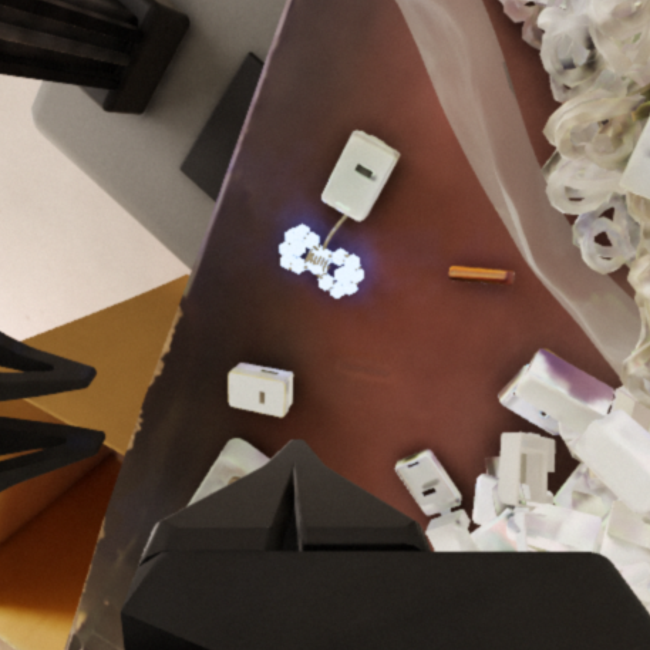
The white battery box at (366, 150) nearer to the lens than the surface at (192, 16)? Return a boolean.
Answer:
True
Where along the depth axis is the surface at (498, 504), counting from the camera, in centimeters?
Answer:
It's 20 centimeters away.
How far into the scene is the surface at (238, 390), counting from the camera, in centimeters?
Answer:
Close to 24 centimeters.
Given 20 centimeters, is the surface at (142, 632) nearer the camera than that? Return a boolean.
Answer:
True
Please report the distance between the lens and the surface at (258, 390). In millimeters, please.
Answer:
Around 234 millimeters.
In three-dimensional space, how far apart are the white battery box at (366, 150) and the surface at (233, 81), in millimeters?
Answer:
Just about 608 millimeters.
